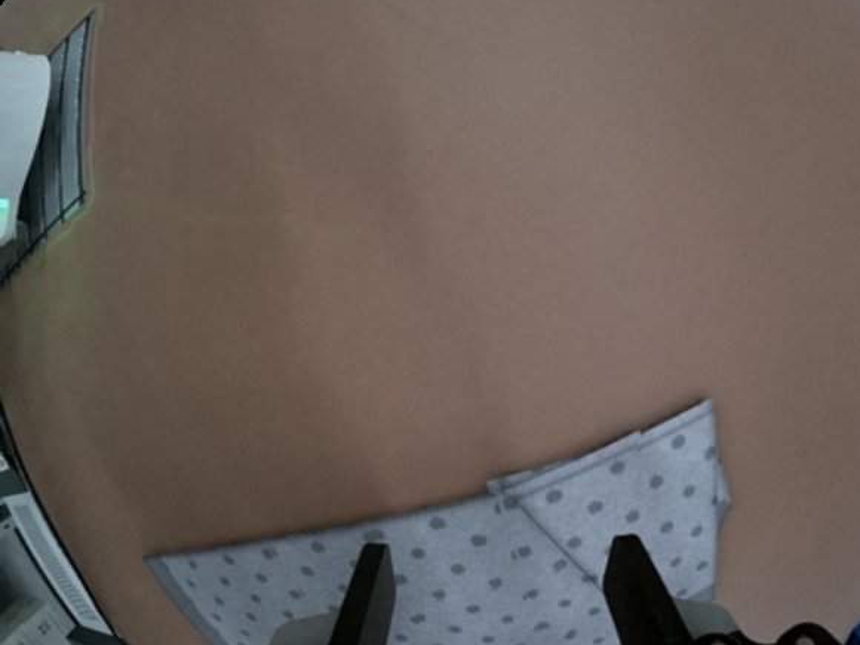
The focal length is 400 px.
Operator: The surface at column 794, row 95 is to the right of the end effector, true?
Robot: Yes
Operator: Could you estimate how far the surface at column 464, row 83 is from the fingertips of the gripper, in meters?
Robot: 0.198
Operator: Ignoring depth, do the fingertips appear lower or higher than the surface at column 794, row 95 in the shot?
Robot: Lower
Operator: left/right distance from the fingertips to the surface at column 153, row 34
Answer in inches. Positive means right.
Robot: -8.9
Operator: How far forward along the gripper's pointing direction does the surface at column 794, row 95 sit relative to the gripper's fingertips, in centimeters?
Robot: 11.3
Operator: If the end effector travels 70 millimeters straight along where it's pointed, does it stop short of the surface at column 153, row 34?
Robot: Yes
